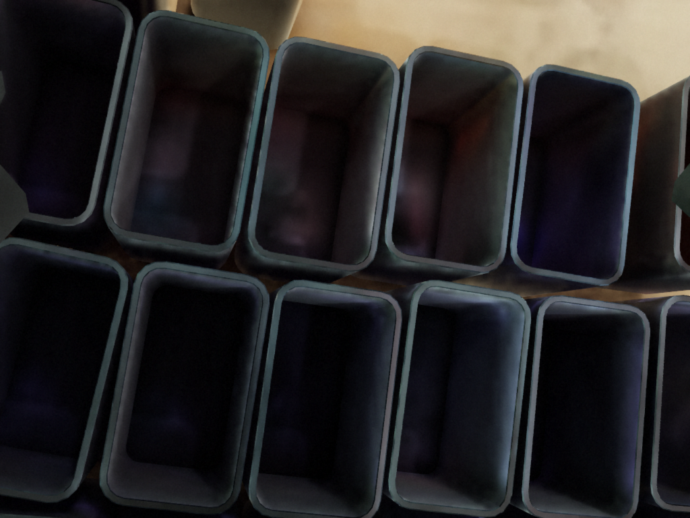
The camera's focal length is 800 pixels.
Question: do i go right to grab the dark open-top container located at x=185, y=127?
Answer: No.

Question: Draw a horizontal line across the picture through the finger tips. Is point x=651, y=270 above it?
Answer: No.

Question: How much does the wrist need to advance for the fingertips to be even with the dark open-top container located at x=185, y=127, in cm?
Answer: 10.2 centimeters.

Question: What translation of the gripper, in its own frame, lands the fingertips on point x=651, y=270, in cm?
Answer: Right 8.3 centimeters, down 6.3 centimeters, forward 6.7 centimeters.

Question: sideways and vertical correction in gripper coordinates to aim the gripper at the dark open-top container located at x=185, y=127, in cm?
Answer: Left 4.6 centimeters, down 3.3 centimeters.

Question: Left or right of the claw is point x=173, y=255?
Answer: Left.

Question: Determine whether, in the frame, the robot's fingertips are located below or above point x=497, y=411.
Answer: Above.

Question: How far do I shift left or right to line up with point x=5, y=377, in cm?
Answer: Left 8.9 centimeters.

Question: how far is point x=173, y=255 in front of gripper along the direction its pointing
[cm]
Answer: 5.5 centimeters.

